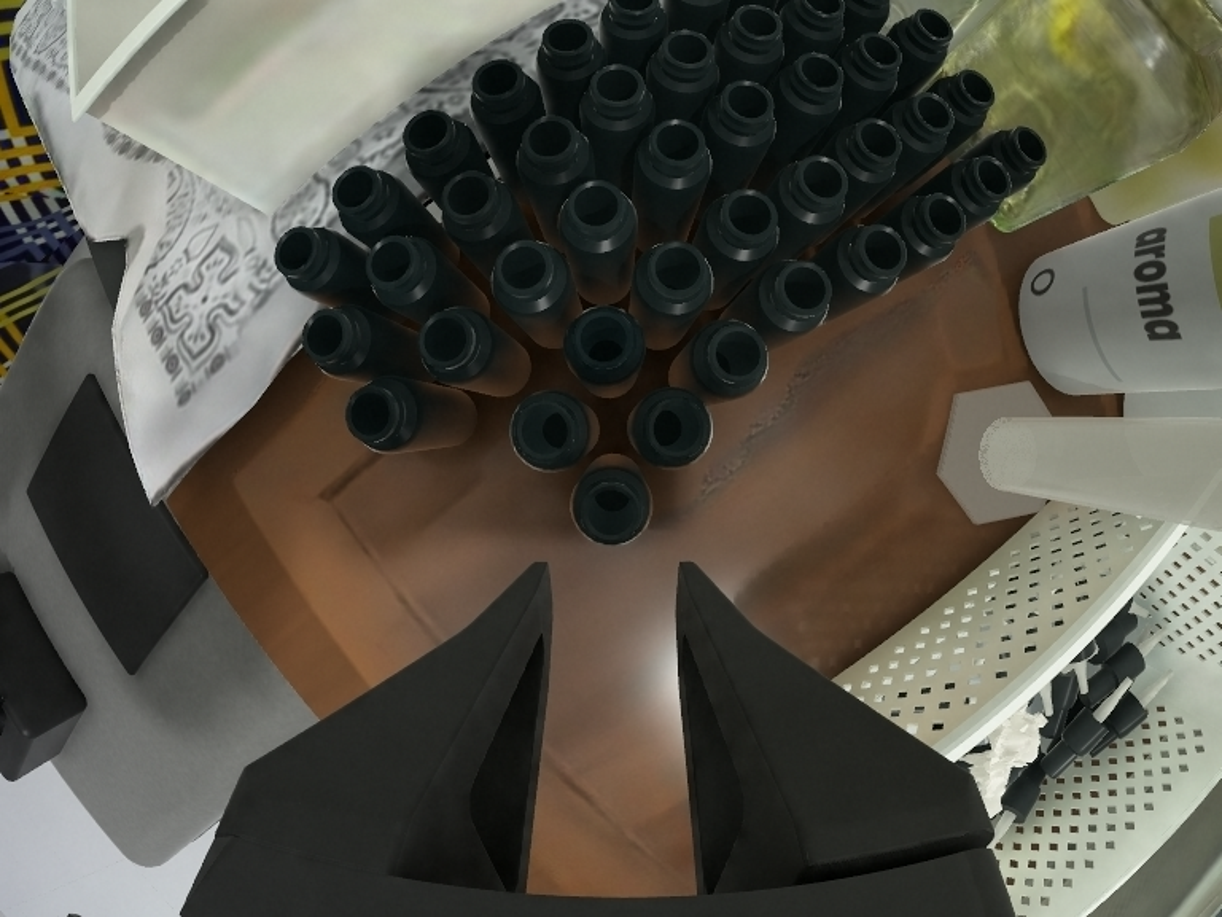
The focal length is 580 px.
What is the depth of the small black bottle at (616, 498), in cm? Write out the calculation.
Actual span ≈ 1.8 cm
Opposite edges: (573, 520), (645, 484)
Span in the image = √((645 − 573)² + (520 − 484)²) = 80 px
Distance from the camera = focal length × actual span / span in the image = 580 × 1.8 / 80 = 13.1 cm
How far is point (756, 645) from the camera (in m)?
0.073
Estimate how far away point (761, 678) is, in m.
0.064
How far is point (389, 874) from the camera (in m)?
0.035
